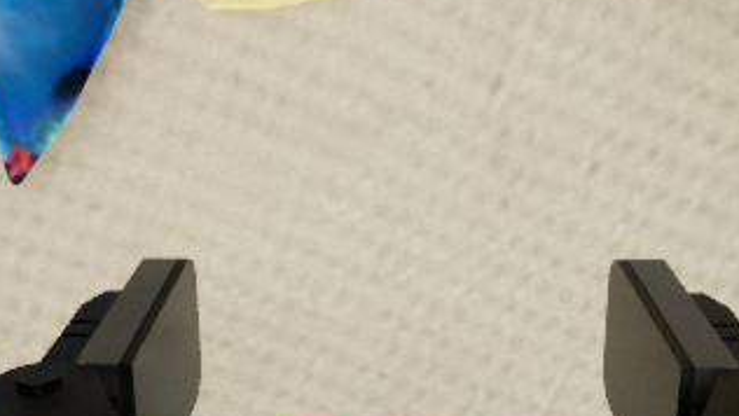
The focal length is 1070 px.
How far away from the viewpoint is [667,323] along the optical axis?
12.8 cm

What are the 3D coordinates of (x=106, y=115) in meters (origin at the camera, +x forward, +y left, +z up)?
(0.324, 0.080, 0.028)

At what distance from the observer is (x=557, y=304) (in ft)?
1.180

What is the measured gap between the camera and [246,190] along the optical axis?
0.337 meters

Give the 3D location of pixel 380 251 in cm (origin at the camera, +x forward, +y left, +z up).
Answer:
(34.8, -0.3, -1.4)

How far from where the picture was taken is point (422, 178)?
33.7cm

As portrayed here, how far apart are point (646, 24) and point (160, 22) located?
143 mm

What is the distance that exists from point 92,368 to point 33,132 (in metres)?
0.199

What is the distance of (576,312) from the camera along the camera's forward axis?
0.361m

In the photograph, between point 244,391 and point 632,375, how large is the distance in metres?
0.250

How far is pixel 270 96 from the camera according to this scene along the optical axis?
0.323 meters

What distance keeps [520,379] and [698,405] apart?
0.260 meters

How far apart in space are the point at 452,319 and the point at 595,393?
0.060m

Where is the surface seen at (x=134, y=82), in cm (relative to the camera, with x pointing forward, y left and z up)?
(32.0, 7.1, 3.8)

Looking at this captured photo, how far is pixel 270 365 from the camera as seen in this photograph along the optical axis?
368 millimetres

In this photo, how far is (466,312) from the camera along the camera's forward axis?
360 mm

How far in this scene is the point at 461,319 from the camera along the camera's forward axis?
1.185 feet

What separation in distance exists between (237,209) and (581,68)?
0.379 feet
